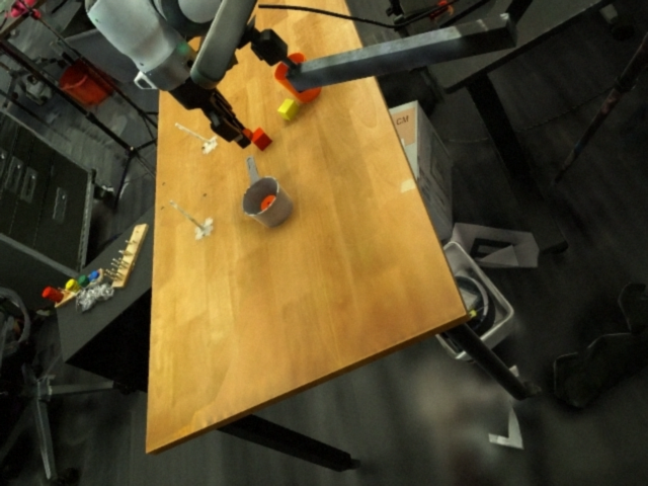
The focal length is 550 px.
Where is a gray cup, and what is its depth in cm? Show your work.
Location: (253, 195)
Edges: (244, 212), (276, 179)
Apparent span = sqrt((276 - 244)^2 + (212 - 179)^2) = 46 px
True span ≈ 8.6 cm
Depth = focal length * true span / apparent span = 550 * 8.6 / 46 = 102.8 cm
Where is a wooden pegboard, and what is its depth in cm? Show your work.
Location: (130, 263)
Edges: (112, 287), (136, 225)
Apparent span = sqrt((136 - 112)^2 + (287 - 225)^2) = 66 px
True span ≈ 21.7 cm
Depth = focal length * true span / apparent span = 550 * 21.7 / 66 = 180.8 cm
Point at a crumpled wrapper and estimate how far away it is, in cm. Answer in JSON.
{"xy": [87, 299], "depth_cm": 168.3}
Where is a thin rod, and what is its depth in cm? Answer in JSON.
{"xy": [203, 229], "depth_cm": 116.3}
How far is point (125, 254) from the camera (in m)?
1.706
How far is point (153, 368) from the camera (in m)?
1.047
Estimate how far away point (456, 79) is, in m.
0.936
